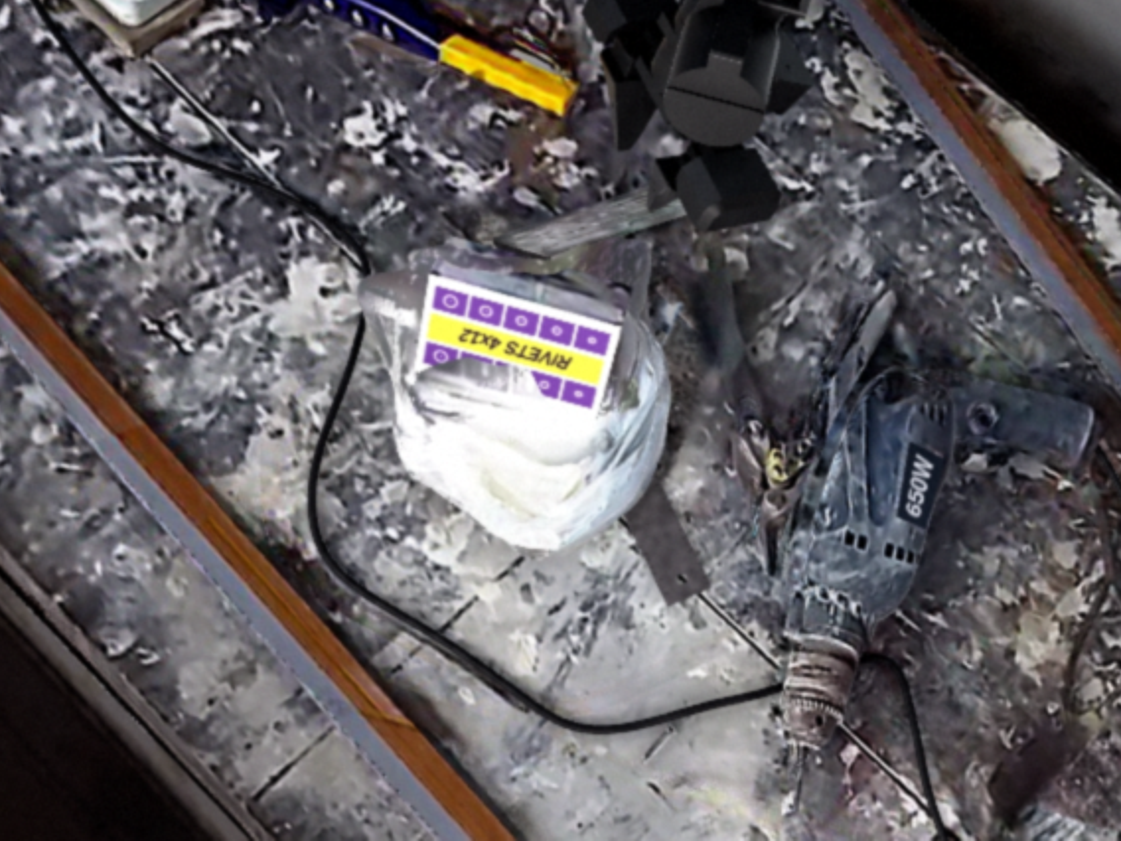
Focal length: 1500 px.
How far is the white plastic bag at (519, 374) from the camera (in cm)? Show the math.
Actual size ≈ 18.9 cm
Opposite edges: (501, 256), (548, 558)
Size in the image = √((548 − 501)² + (558 − 256)²) = 306 px
Distance = focal length × actual size / size in the image = 1500 × 18.9 / 306 = 92.6 cm
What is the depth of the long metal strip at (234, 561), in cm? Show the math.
Actual size ≈ 3.3 cm
Opposite edges: (211, 583), (254, 544)
Size in the image = √((254 − 211)² + (583 − 544)²) = 58 px
Distance = focal length × actual size / size in the image = 1500 × 3.3 / 58 = 85.3 cm
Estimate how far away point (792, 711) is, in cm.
91.1
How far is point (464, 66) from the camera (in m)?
1.102
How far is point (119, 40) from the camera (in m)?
1.062
